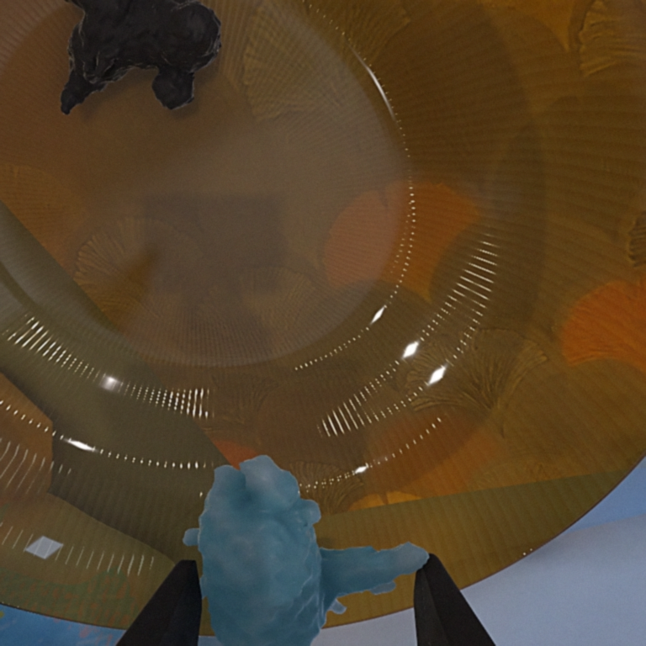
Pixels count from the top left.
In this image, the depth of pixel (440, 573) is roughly 10.0 cm.
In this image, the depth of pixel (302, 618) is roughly 10.1 cm.
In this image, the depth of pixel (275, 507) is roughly 9.0 cm.
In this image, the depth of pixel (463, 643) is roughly 8.3 cm.
